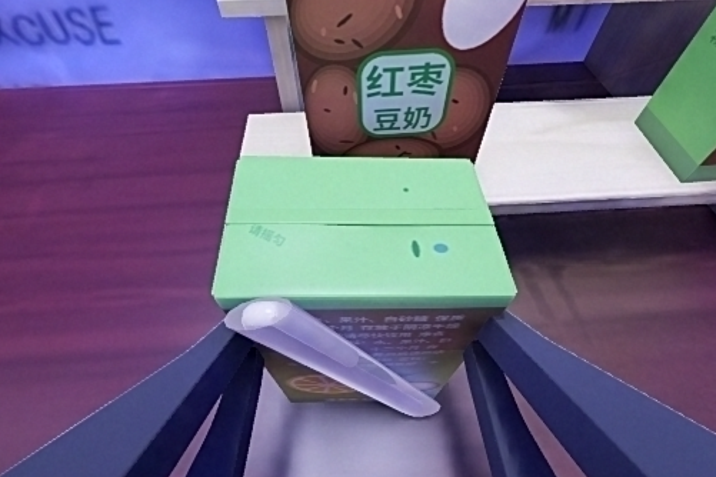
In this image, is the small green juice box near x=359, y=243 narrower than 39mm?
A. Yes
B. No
B.
